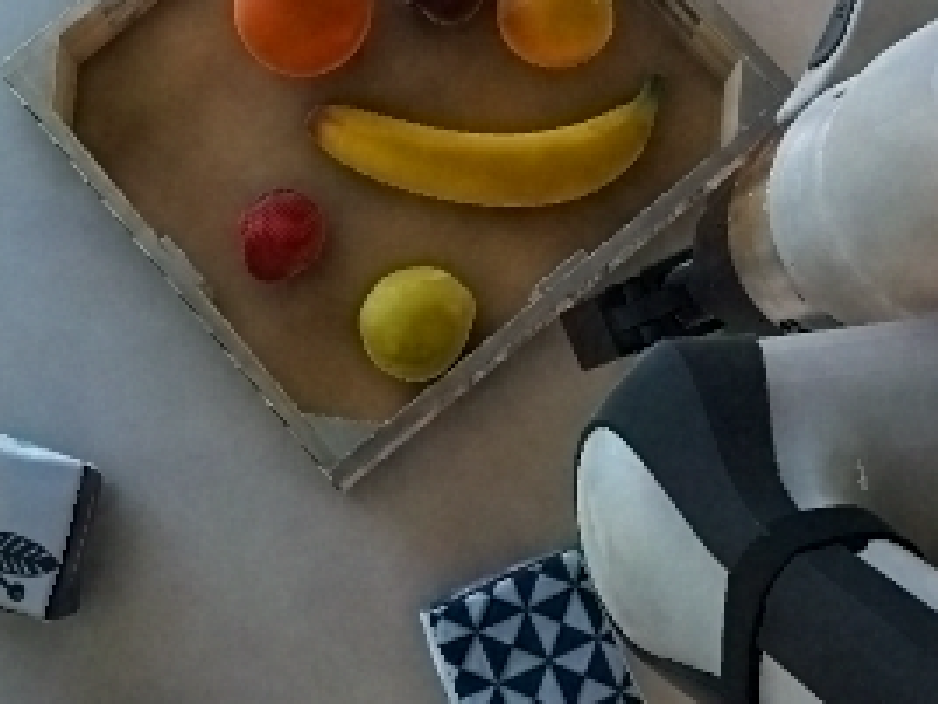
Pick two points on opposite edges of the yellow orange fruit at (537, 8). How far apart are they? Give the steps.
Actual span ≈ 5.7 cm
Opposite edges: (497, 8), (611, 8)
Apparent span = 611 − 497 = 114 px
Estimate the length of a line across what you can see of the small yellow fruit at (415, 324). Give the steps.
Actual span ≈ 5.8 cm
Opposite edges: (376, 364), (458, 282)
Apparent span = √((458 − 376)² + (364 − 282)²) = 116 px
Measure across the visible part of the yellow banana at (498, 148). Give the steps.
Actual span ≈ 15.4 cm
Opposite edges: (347, 164), (650, 132)
Apparent span = √((650 − 347)² + (164 − 132)²) = 305 px
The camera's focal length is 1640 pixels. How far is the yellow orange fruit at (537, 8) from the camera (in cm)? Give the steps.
Depth = focal length × actual span / apparent span = 1640 × 5.7 / 114 = 82.0 cm
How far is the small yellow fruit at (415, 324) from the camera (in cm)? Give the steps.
Depth = focal length × actual span / apparent span = 1640 × 5.8 / 116 = 82.0 cm
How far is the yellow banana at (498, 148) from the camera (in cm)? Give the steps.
Depth = focal length × actual span / apparent span = 1640 × 15.4 / 305 = 82.8 cm
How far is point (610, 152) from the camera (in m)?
0.828
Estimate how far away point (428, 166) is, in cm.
83.3
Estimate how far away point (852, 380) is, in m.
0.428
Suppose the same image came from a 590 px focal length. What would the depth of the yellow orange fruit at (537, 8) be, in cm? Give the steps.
Depth = focal length × actual span / apparent span = 590 × 5.7 / 114 = 29.5 cm
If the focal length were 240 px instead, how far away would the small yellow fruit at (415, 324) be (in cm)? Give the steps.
Depth = focal length × actual span / apparent span = 240 × 5.8 / 116 = 12.0 cm
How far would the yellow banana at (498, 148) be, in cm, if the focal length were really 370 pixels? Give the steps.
Depth = focal length × actual span / apparent span = 370 × 15.4 / 305 = 18.7 cm
